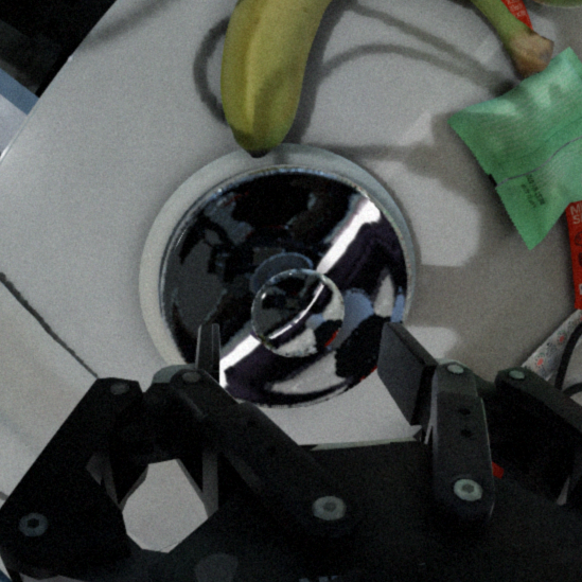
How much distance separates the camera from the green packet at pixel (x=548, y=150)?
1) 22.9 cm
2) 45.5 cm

1) 22.9 cm

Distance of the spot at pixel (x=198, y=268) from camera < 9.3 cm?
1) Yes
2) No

2) No

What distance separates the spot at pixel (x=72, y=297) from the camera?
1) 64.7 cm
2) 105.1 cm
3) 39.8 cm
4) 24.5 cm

4) 24.5 cm

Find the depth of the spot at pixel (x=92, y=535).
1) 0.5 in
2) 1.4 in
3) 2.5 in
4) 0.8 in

3) 2.5 in

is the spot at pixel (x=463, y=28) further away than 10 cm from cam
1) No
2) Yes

2) Yes

